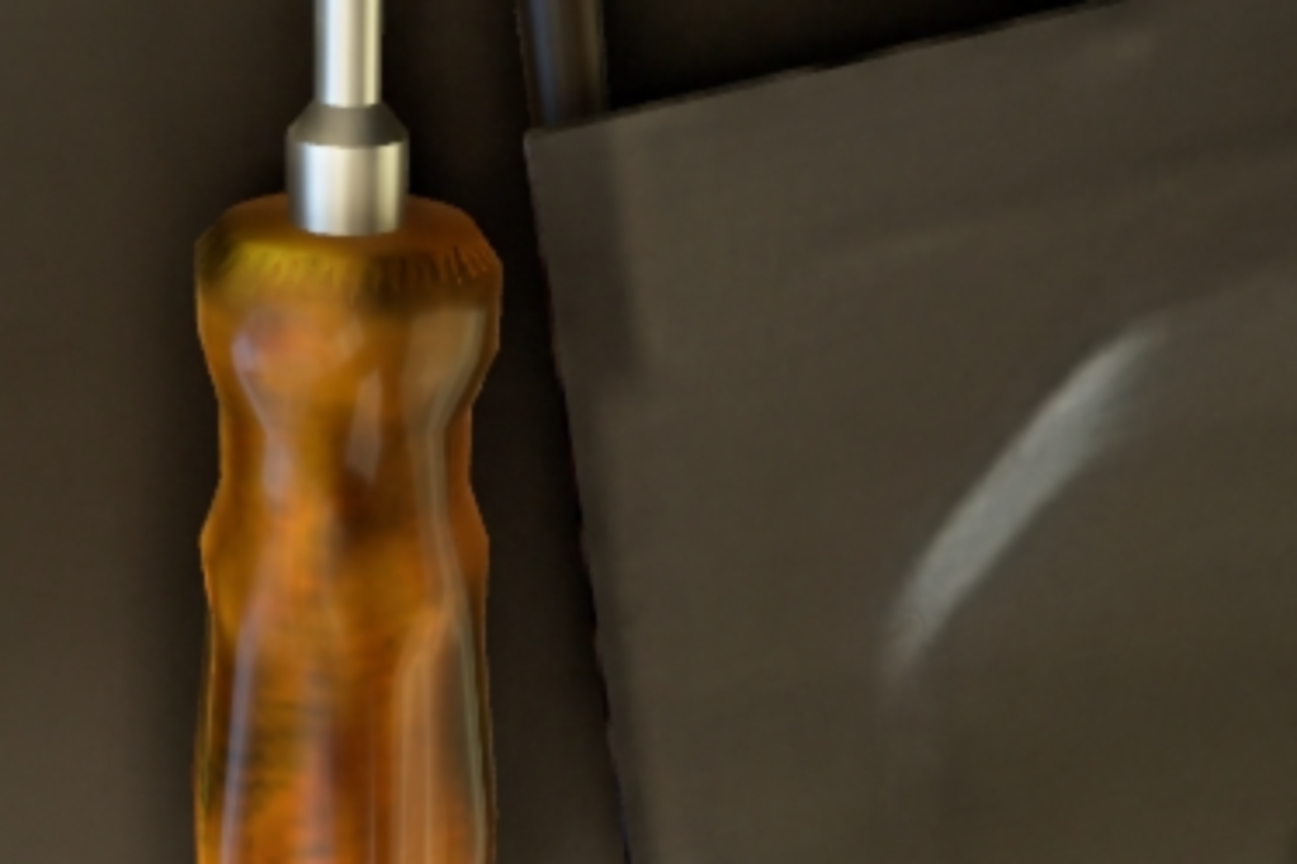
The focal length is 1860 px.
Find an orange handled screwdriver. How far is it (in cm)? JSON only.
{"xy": [404, 324], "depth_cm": 15.9}
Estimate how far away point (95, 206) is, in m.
0.18
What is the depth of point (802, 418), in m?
0.19
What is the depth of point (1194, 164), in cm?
18.8
